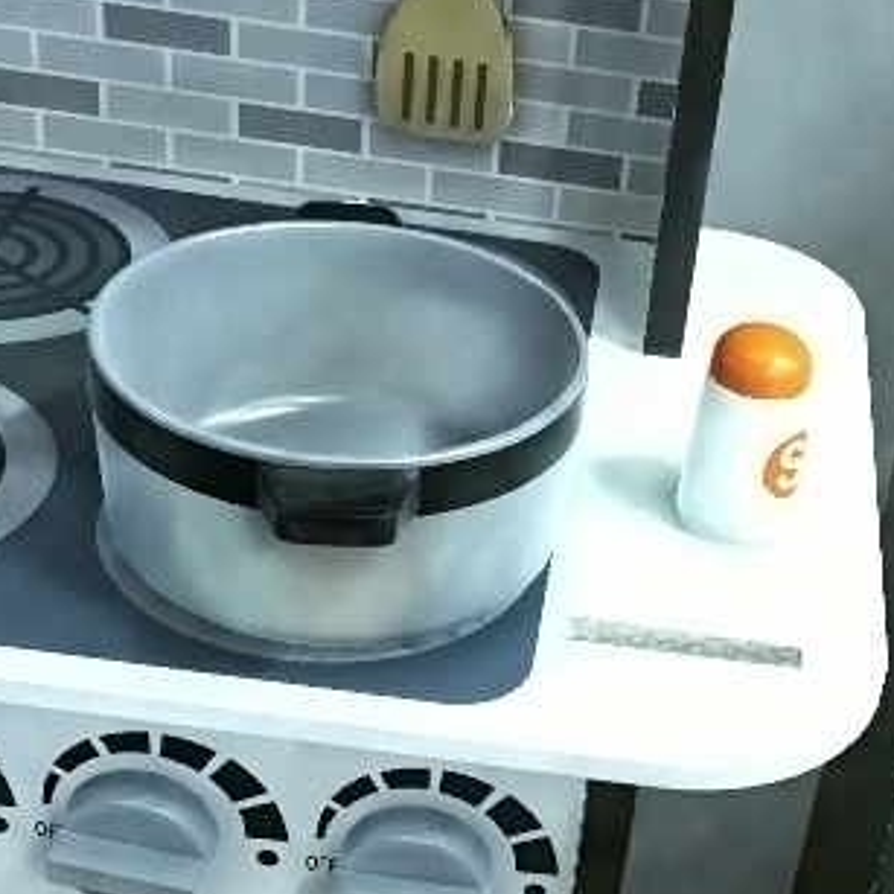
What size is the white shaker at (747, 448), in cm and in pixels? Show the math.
Physical size ≈ 6.1 cm
Opposite edges: (729, 541), (773, 323)
Size in the image = √((773 - 729)² + (541 - 323)²) = 222 px
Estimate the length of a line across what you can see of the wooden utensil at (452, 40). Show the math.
Physical size ≈ 4.3 cm
Opposite edges: (382, 40), (511, 40)
Size in the image = 511 - 382 = 129 px
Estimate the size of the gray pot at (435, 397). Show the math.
Physical size ≈ 11.7 cm
Opposite edges: (93, 423), (581, 423)
Size in the image = 581 - 93 = 488 px
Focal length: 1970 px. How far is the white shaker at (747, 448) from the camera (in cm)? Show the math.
Depth = focal length · physical size / size in the image = 1970 · 6.1 / 222 = 54.1 cm
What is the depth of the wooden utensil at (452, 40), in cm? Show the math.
Depth = focal length · physical size / size in the image = 1970 · 4.3 / 129 = 65.7 cm
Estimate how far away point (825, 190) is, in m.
0.939
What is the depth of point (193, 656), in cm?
48.0
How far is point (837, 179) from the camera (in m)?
0.935
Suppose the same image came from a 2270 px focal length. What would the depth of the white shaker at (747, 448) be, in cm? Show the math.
Depth = focal length · physical size / size in the image = 2270 · 6.1 / 222 = 62.4 cm
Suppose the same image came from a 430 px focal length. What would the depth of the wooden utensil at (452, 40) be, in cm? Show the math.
Depth = focal length · physical size / size in the image = 430 · 4.3 / 129 = 14.3 cm
